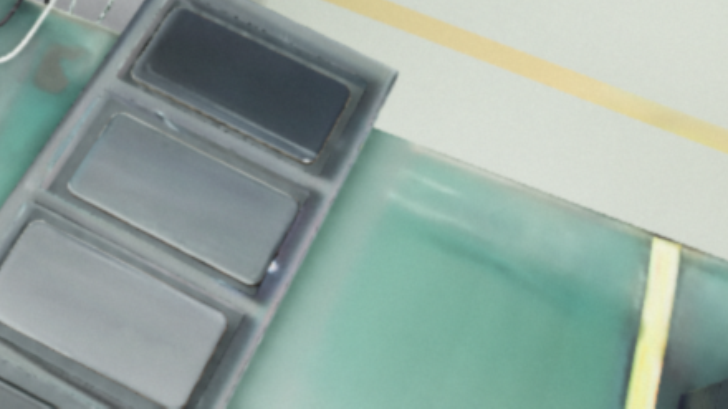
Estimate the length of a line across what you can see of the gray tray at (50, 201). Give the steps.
True size ≈ 20.7 cm
Opposite edges: (27, 169), (264, 333)
Size in pixels = √((264 - 27)² + (333 - 169)²) = 288 px
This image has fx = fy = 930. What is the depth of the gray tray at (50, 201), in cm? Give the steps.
Depth = focal length · true size / size in pixels = 930 · 20.7 / 288 = 66.8 cm
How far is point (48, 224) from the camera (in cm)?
66.3
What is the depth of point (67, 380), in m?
0.614
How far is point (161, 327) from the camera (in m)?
0.641
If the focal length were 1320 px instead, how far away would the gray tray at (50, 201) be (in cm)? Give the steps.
Depth = focal length · true size / size in pixels = 1320 · 20.7 / 288 = 94.9 cm
